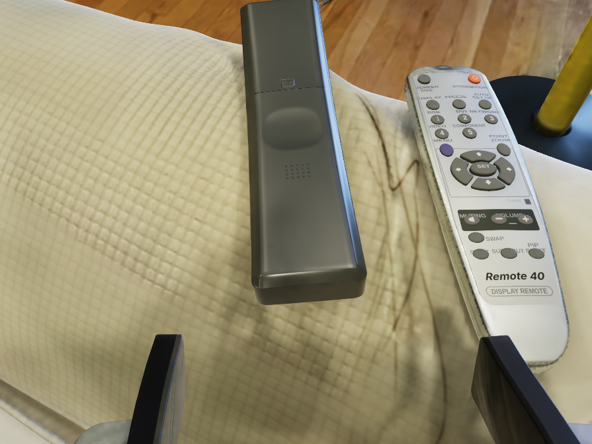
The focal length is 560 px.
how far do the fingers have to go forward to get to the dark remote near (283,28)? 20.1 centimetres
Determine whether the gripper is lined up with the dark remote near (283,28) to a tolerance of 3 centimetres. No
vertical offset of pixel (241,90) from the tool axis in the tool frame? 1.9 centimetres up
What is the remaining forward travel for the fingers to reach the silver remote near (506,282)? 6.8 centimetres
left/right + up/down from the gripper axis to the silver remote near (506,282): 8.4 centimetres to the right; 2.9 centimetres down
